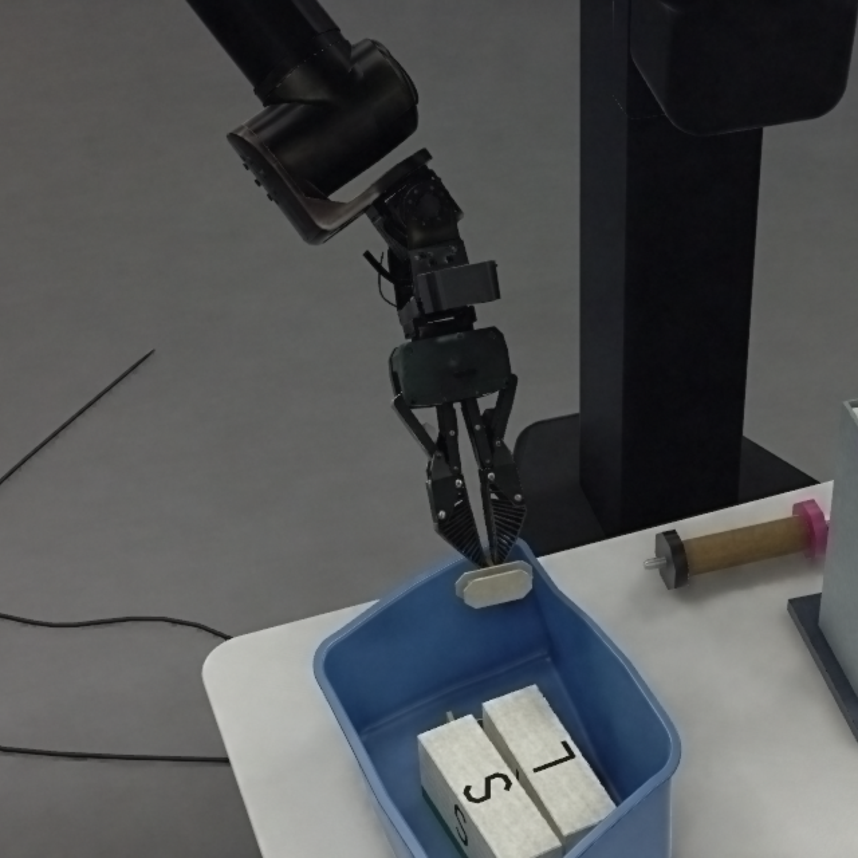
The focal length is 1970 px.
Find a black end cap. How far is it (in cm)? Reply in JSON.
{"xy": [668, 544], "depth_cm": 161.8}
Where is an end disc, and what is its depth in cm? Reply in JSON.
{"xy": [814, 528], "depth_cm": 164.6}
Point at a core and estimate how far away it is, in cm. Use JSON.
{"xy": [719, 546], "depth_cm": 163.4}
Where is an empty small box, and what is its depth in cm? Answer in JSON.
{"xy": [472, 798], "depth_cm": 137.3}
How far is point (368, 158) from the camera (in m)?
1.399
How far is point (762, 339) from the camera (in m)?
3.255
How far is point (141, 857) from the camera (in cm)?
239.6
